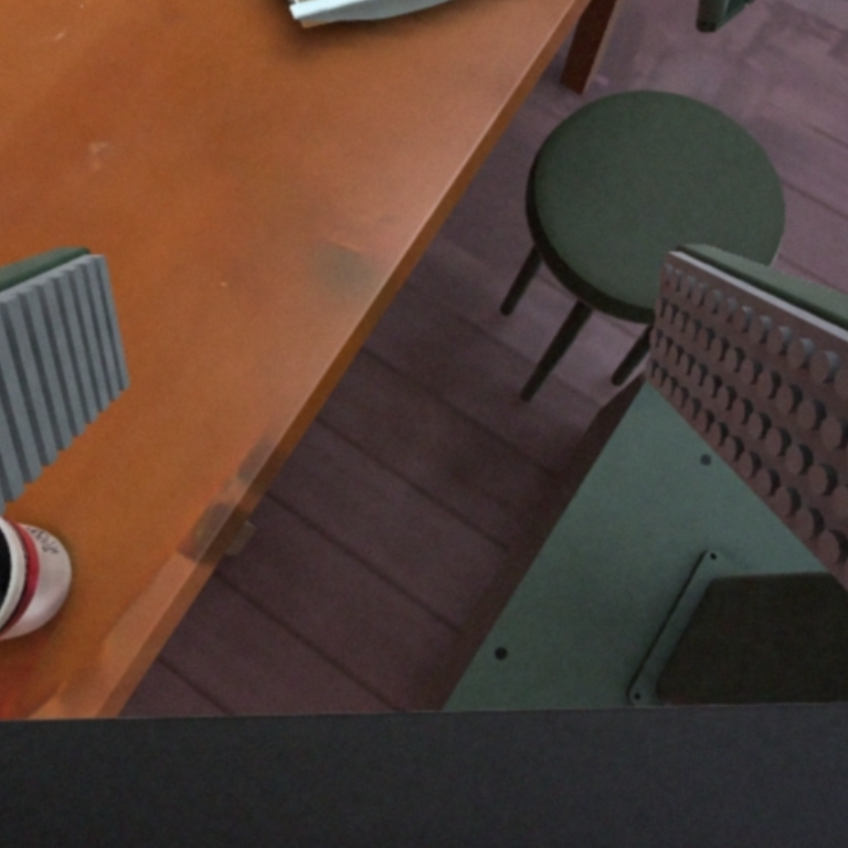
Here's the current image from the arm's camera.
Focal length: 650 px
left or right of the gripper, the point at 19,98? Use a full sentence. To center on the point at 19,98, the arm must translate left.
In its own camera frame, must the tool tip rise or drop to point straight at the point at 557,46? Use a full sentence. In the camera picture, the vertical way to aim at the point at 557,46 is up.
Which direction and how far sideways to align the fingertips with the point at 557,46? No need to be exact. Use a full sentence. Lining my fingers up with the point at 557,46 takes a sideways move of 10 cm to the right.
How far in front of the end effector tip, along its axis, is the point at 557,46? No need to be exact. Use a full sentence. Projected onto the approach axis, the distance from the fingertips to the point at 557,46 comes to 31 cm.
Along the approach axis only, how far from the fingertips to the point at 19,98? No need to be exact. Use a full sentence. The approach depth from the fingertips to the point at 19,98 is about 26 cm.
How much higher or lower than the tool line is the point at 19,98, as seen by the wrist camera? No need to be exact. Use a full sentence. Viewed through the wrist-mounted camera, the point at 19,98 is displaced vertically from the gripper's boresight by 4 cm up.
